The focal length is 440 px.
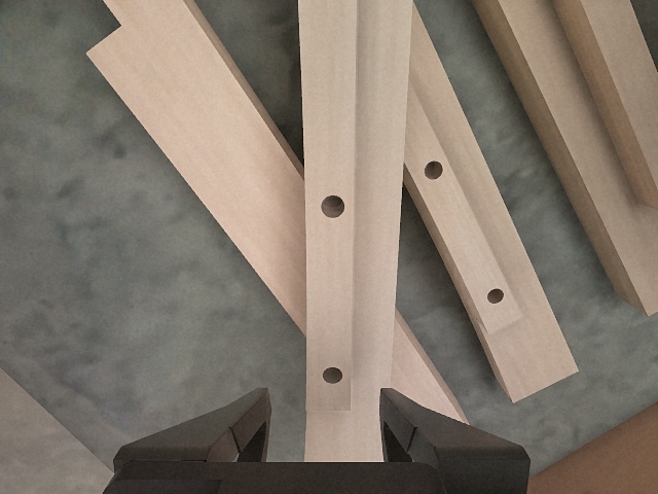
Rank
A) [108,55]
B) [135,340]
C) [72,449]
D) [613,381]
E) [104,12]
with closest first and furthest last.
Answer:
[108,55]
[104,12]
[135,340]
[613,381]
[72,449]

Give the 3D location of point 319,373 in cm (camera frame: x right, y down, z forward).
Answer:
(-0.4, 5.7, 19.9)

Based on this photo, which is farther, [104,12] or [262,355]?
[262,355]

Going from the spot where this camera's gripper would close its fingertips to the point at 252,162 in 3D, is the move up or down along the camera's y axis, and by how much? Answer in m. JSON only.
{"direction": "up", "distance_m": 0.103}

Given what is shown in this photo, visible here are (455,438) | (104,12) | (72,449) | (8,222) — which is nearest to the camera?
(455,438)

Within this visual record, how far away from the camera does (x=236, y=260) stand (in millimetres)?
275

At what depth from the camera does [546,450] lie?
0.346 meters

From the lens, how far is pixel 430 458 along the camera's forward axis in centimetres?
10.1

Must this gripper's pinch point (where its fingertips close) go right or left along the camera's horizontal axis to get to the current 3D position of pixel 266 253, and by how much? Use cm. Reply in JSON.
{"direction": "left", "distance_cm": 3.1}

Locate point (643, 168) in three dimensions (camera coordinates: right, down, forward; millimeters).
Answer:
(160, -40, 224)

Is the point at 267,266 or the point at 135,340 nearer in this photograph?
the point at 267,266

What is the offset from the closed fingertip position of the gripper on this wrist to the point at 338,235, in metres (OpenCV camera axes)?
(0.005, -0.066, 0.000)

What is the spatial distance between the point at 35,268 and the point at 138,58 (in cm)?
15.5

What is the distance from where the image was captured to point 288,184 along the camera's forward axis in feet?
0.722

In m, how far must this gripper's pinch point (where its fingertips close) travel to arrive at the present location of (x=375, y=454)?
0.094

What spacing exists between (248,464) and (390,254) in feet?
0.403

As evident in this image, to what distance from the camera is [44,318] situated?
28.1 centimetres

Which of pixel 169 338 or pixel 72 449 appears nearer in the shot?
pixel 169 338

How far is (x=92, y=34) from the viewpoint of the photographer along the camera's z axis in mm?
228

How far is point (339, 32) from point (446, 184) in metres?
0.097

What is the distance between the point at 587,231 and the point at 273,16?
0.228m

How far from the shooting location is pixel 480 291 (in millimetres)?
238

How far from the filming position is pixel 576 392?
32.8 cm

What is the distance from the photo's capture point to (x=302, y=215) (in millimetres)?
226

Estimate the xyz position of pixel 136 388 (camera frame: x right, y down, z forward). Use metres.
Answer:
(-0.133, 0.098, 0.303)

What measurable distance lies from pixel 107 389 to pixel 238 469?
25.5cm

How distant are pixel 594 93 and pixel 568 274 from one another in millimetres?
122
